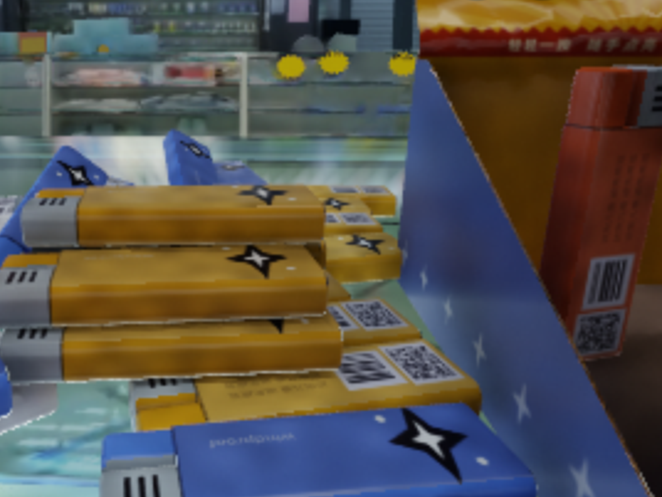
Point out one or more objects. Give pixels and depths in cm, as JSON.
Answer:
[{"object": "yellow lighter", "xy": [188, 297], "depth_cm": 13.0}, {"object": "orange lighter", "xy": [591, 186], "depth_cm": 16.7}]

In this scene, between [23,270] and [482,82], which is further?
[482,82]

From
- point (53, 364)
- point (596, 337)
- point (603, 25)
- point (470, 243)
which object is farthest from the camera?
point (603, 25)

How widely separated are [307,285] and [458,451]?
0.044m

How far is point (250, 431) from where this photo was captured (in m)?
0.121

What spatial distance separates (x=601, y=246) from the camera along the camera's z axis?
0.175m

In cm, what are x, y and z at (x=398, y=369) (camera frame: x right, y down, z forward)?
(1.3, 2.9, 15.2)

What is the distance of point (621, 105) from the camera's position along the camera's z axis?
0.162 m

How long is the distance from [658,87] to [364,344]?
9.9cm

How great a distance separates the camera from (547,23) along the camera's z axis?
0.211 meters

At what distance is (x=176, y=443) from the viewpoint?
114 mm

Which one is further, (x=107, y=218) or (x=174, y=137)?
(x=174, y=137)

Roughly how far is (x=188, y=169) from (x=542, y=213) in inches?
5.42

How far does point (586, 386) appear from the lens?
0.391 feet

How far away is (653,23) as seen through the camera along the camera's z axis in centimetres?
21.4

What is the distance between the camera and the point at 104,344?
0.123 metres

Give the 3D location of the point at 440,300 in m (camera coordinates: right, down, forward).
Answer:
(0.029, 0.014, 0.188)

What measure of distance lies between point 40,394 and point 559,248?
143 millimetres
